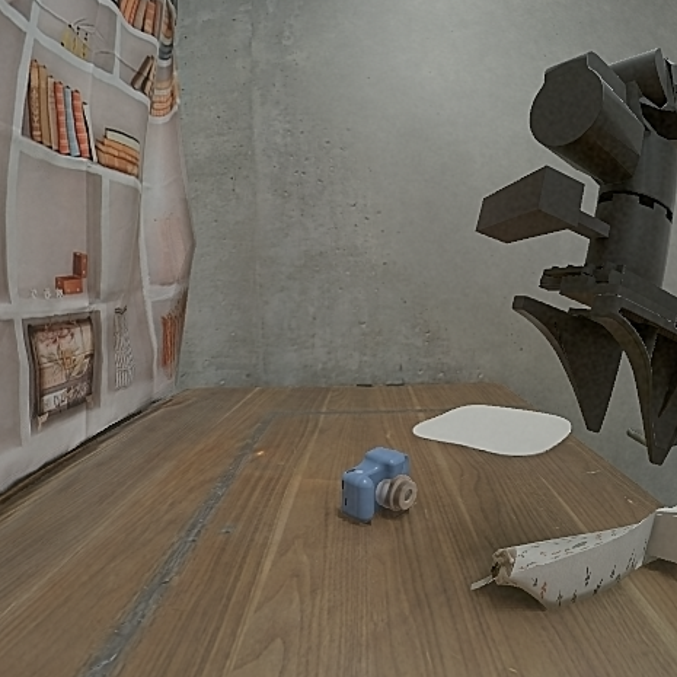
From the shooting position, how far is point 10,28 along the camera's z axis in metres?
0.340

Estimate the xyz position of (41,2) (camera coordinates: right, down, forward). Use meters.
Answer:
(-0.374, -0.446, 0.381)

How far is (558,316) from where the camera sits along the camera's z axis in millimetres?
302

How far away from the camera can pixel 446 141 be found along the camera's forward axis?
960 mm

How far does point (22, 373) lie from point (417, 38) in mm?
1089

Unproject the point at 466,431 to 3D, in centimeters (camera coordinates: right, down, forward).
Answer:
(19.2, 13.8, 64.8)

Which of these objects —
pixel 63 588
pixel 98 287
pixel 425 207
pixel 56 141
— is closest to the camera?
pixel 63 588

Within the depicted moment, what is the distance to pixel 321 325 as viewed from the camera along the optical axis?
1.017 metres

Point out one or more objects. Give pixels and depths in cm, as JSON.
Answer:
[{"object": "thin white slab", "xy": [513, 427], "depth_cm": 65.4}]

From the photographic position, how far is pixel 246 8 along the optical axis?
0.955 metres

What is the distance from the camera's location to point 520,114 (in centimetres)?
94.0

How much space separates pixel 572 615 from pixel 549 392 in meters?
0.830

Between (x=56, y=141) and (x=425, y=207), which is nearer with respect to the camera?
(x=56, y=141)

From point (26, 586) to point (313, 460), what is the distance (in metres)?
0.375

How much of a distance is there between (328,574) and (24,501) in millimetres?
355

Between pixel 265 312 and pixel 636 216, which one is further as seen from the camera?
pixel 265 312

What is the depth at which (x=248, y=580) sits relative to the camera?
30.6 centimetres

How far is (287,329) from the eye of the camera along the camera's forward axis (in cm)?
102.3
